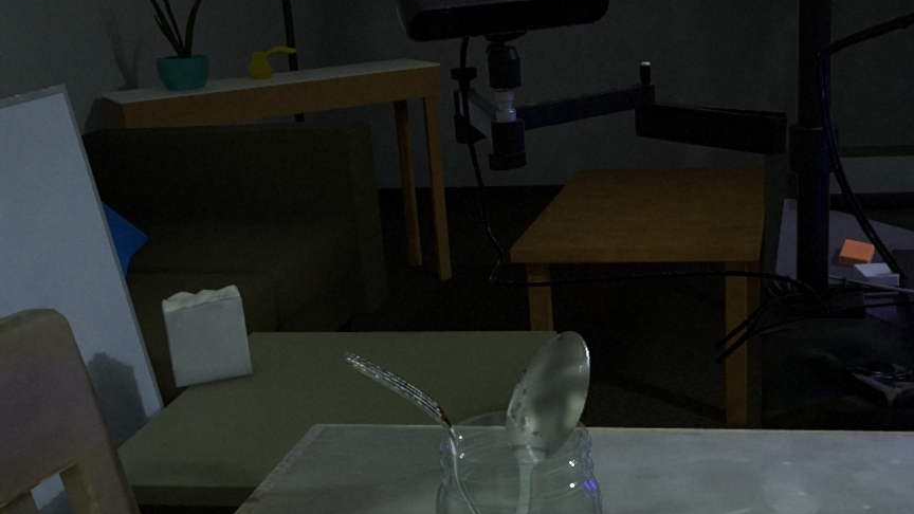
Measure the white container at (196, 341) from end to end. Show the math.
Physical span ≈ 14.2 cm
Edges: (199, 291), (215, 380)
Apparent span = √((215 − 199)² + (380 − 291)²) = 90 px
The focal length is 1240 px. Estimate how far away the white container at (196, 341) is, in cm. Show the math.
Depth = focal length × physical span / apparent span = 1240 × 14.2 / 90 = 195.6 cm
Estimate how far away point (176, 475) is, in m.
1.624
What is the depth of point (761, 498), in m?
0.786
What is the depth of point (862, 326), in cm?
115.7
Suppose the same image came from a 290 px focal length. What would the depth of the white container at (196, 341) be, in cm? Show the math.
Depth = focal length × physical span / apparent span = 290 × 14.2 / 90 = 45.8 cm
